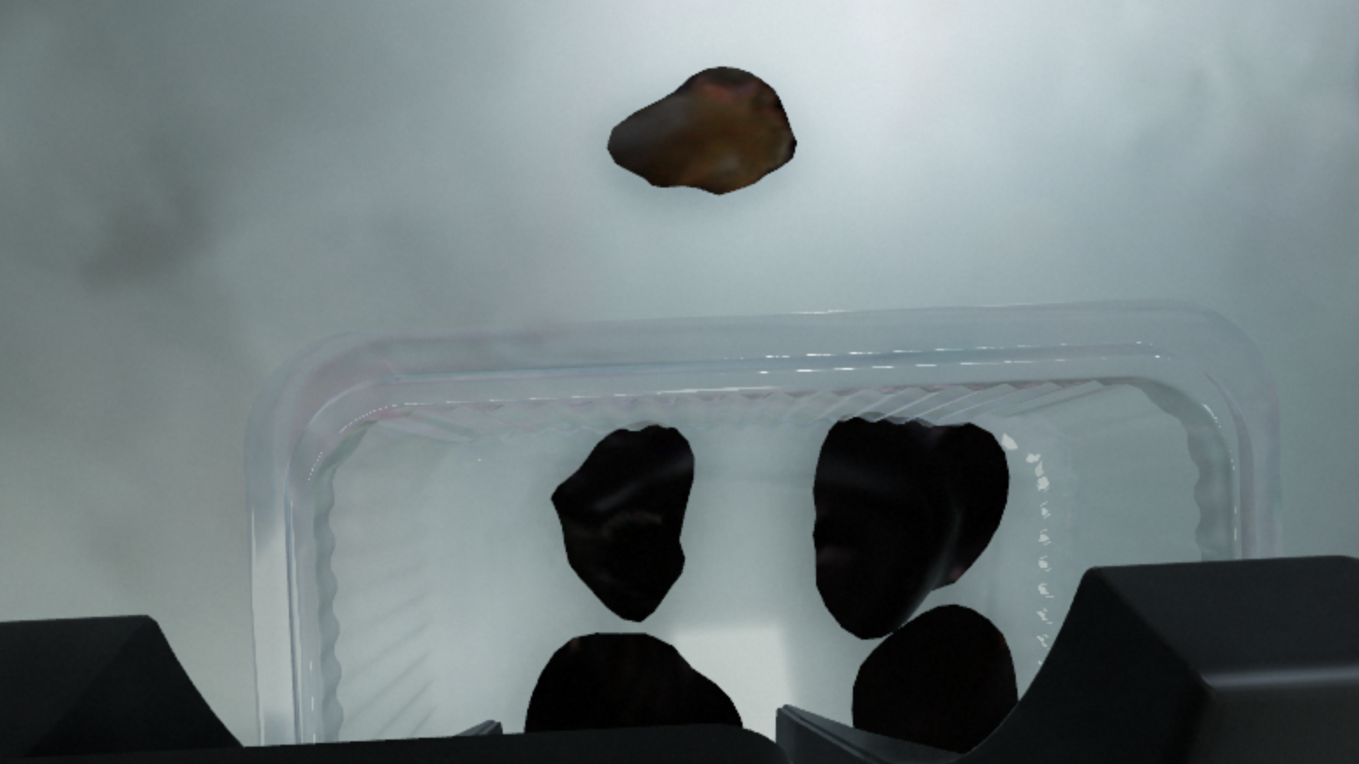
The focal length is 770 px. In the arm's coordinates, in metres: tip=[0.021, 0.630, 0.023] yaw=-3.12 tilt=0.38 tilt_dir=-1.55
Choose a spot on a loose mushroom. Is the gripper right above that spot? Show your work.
Loose mushroom: pixel (880, 545)
Where the gripper would land: (638, 693)
Gap right in the image ≈ 0.050 m
Gap up in the image ≈ 0.032 m
Image right, in the arm's axes = (cos(yaw), sin(yaw)) = (cos(-3.12), sin(-3.12)) = (-1.000, -0.022)
Image up, in the arm's axes = (-sin(yaw), cos(yaw)) = (0.022, -1.000)
Move = gap right · image right + gap up · image up = 0.050 · (-1.000, -0.022) + 0.032 · (0.022, -1.000) = (-0.049, -0.033) m
New position = tip + move = (0.021, 0.630) + (-0.049, -0.033) = (-0.028, 0.597) m
Distance to move = √((-0.049)² + (-0.033)²) = 0.059 m
Lined up (within 0.02 m)? 0.059 ≥ 0.02, so no
